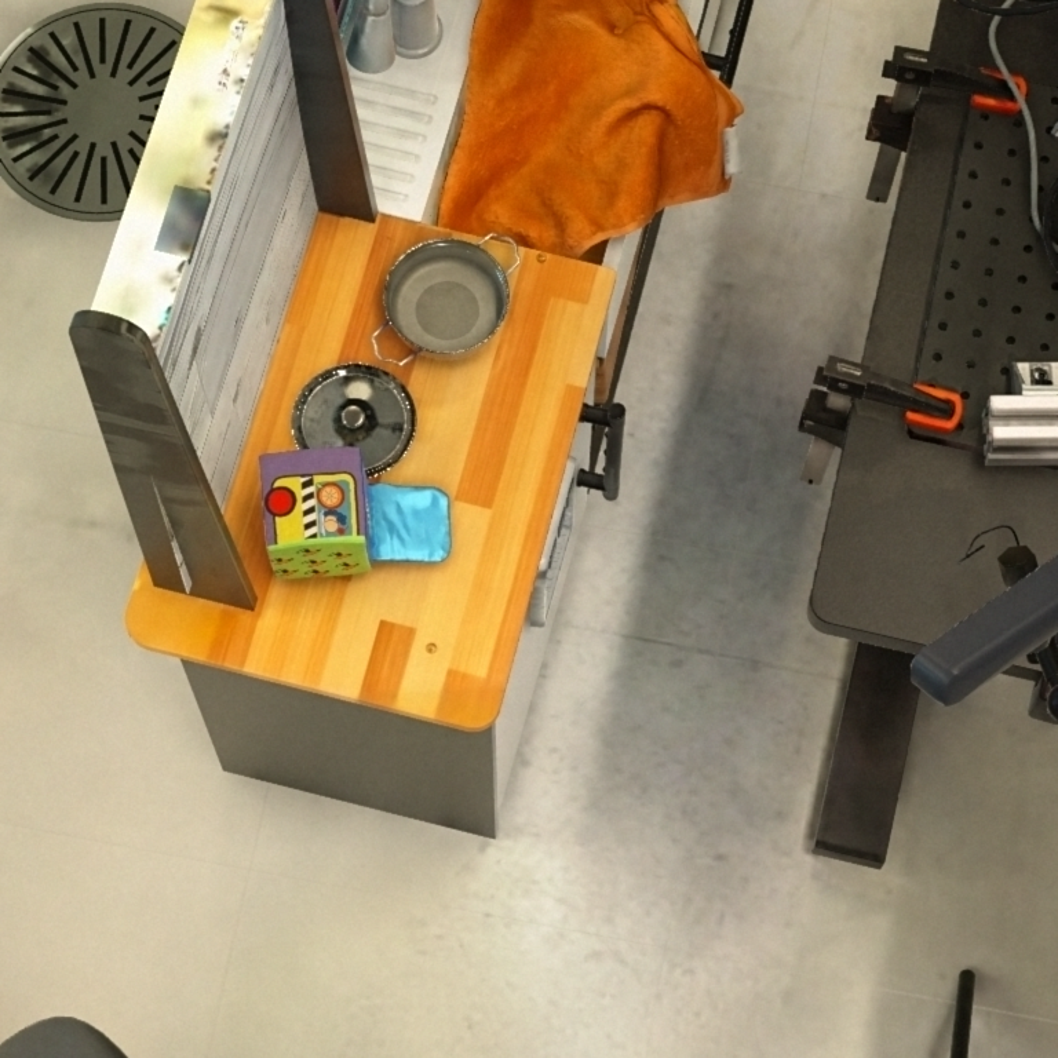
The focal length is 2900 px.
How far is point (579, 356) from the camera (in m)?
2.300
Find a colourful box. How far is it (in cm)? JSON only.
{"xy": [327, 539], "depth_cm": 216.4}
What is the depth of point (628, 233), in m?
2.347
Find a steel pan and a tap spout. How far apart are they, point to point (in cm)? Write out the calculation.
Steel pan: pixel (449, 283), depth ≈ 231.9 cm
Tap spout: pixel (374, 14), depth ≈ 219.2 cm
Gap across the image ≈ 20.0 cm
Depth gap = 231.9 - 219.2 = 12.7 cm
Total distance = sqrt(gap across the image^2 + depth gap^2) = sqrt(20.0^2 + 12.7^2) = 23.7 cm
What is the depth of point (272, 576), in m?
2.238
